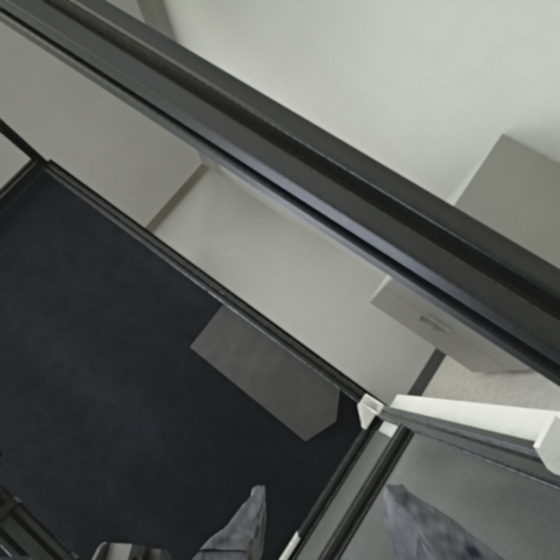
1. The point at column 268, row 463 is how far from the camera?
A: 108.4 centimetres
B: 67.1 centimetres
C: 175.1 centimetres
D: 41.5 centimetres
B
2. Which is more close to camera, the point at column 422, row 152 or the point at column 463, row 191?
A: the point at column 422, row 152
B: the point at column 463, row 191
B
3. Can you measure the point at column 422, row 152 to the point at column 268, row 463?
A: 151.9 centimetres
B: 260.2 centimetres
A
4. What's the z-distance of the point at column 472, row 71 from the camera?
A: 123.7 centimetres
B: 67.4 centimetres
A
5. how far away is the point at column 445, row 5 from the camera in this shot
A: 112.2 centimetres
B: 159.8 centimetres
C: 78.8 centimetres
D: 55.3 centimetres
A
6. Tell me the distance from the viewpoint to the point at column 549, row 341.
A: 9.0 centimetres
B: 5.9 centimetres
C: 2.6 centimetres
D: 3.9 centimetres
A
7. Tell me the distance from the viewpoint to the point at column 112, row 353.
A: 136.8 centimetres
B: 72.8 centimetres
B
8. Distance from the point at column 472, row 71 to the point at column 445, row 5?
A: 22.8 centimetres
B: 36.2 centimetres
A
